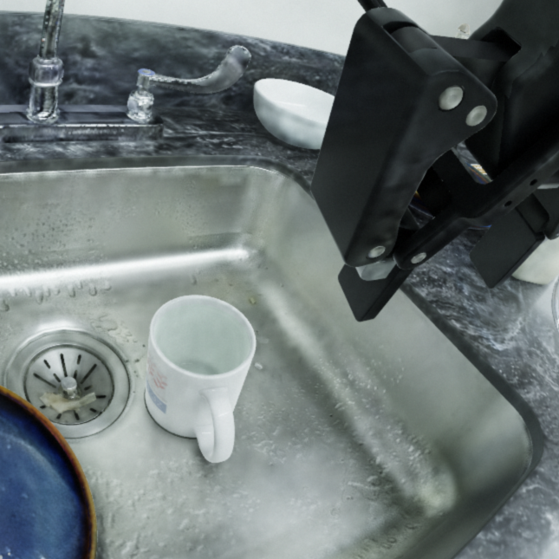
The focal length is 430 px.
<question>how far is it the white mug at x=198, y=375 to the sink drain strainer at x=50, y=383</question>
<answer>around 17.9 centimetres</answer>
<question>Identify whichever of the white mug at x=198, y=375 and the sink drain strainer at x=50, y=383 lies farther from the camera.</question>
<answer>the sink drain strainer</answer>
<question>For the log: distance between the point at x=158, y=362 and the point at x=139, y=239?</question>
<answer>around 19.3 centimetres</answer>
